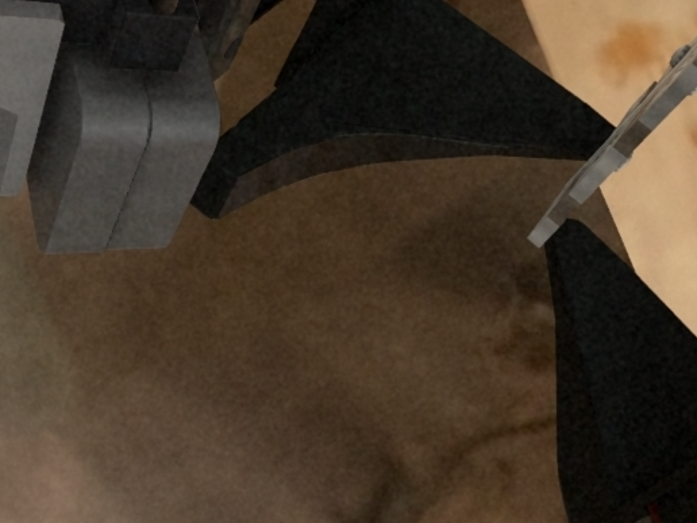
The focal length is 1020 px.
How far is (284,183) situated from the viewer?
0.843ft

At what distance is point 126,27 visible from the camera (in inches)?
5.91

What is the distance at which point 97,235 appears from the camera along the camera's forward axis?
178 mm

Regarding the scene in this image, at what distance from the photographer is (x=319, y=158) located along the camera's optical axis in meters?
0.255

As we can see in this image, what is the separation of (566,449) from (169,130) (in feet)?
0.448

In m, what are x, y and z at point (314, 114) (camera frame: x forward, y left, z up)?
(0.251, 0.009, 0.036)

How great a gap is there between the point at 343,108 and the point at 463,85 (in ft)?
0.130

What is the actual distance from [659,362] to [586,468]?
0.122ft

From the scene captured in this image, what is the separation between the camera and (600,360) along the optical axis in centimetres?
25.0

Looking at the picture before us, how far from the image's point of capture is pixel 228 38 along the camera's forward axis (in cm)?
21.7

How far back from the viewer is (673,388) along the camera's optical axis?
25.5 centimetres

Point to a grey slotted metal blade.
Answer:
[603,164]

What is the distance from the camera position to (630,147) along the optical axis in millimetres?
230

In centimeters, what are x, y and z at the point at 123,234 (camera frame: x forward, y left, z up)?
(18.1, 4.0, 0.5)

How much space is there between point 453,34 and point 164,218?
0.447 feet
